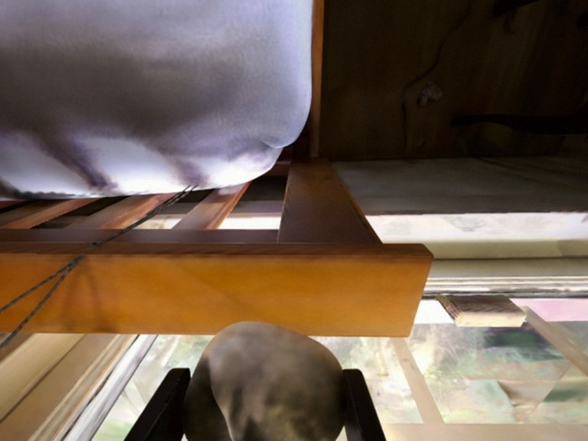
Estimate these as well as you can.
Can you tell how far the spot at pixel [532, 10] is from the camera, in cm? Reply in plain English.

The spot at pixel [532, 10] is at a depth of 75.1 cm.

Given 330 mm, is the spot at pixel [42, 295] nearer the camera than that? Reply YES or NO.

YES.

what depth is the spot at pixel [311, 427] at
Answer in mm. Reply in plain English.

Measured from the camera, the spot at pixel [311, 427] is 70 mm away.

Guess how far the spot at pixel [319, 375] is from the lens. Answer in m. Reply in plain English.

Seen from the camera, the spot at pixel [319, 375] lies at a depth of 0.076 m.

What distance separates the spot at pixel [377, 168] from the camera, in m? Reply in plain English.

From where the picture was taken, the spot at pixel [377, 168] is about 0.828 m away.

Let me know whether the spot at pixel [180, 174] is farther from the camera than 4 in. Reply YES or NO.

YES.

